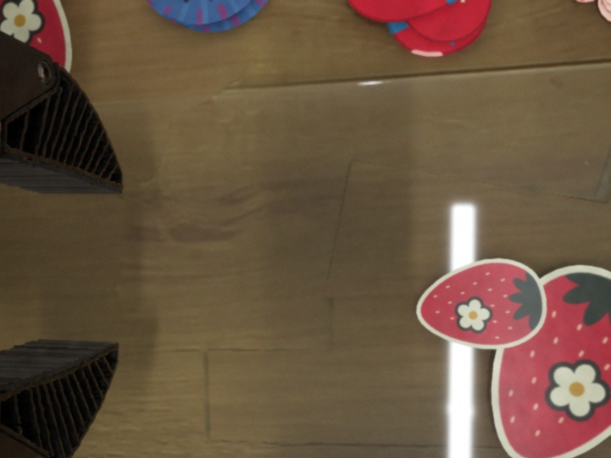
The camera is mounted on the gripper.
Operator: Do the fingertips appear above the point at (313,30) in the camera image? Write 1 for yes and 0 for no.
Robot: 0
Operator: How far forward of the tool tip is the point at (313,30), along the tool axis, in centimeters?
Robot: 5.6 centimeters
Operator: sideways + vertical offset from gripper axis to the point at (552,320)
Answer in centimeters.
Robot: 14.4 centimeters right; 1.8 centimeters down
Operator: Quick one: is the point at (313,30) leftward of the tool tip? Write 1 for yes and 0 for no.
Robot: 0
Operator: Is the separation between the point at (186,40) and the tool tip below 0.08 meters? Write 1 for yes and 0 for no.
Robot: 0
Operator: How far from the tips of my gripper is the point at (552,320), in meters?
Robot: 0.154 meters
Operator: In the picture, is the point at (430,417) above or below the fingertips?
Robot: below
